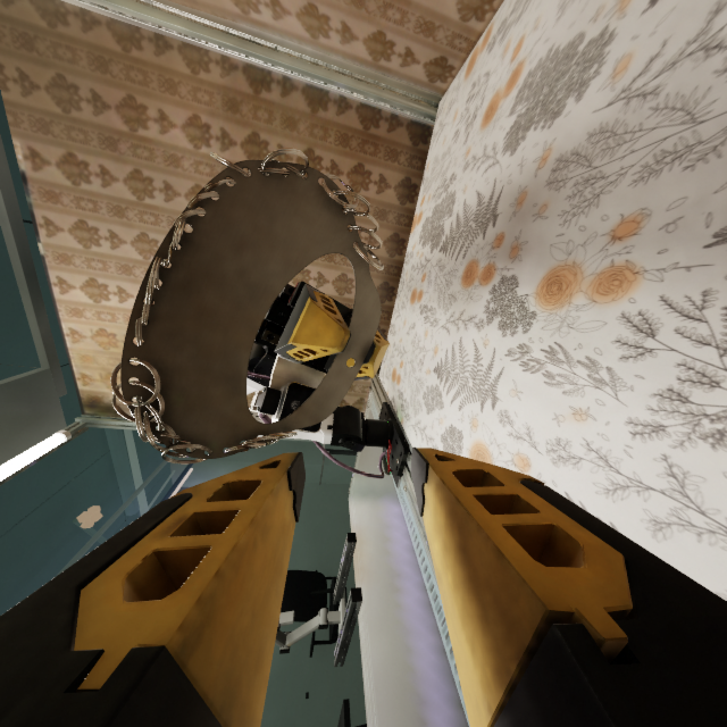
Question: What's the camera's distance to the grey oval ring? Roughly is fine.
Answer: 12 centimeters

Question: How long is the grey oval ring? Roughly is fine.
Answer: 18 centimeters

